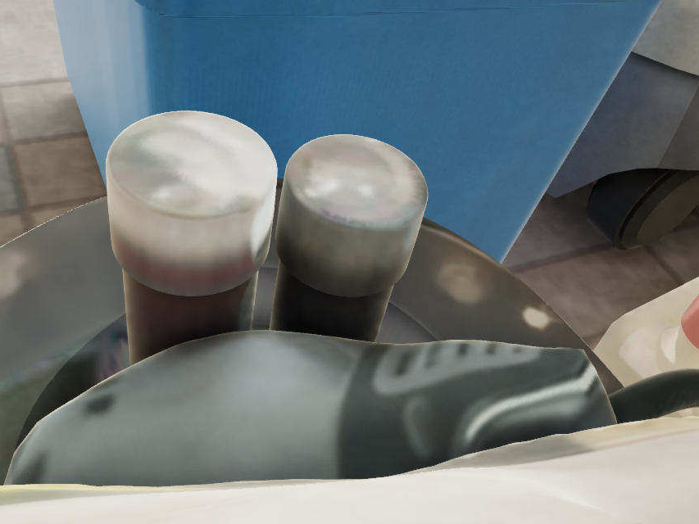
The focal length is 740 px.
Q: What's the range from the camera to point 578,121?
A: The picture puts point 578,121 at a depth of 21.4 inches.
Q: What is the distance between the camera and point 179,428?
A: Looking through the camera, point 179,428 is about 6.4 inches away.
Q: Tell me the distance between point 578,121 and point 307,509.
A: The straight-line distance between point 578,121 and point 307,509 is 19.7 inches.
Q: How far do you reckon point 179,428 is from point 230,297?
A: The segment joining point 179,428 and point 230,297 has a length of 1.3 inches.
Q: What's the distance from my viewpoint to point 230,297?
A: Point 230,297 has a depth from the camera of 7.1 inches.
Q: Report the depth value at point 9,404.
A: In camera coordinates, point 9,404 has a depth of 7.8 inches.
Q: What distance is point 306,313 from the camera at?
A: Point 306,313 lies at roughly 8.1 inches from the camera.
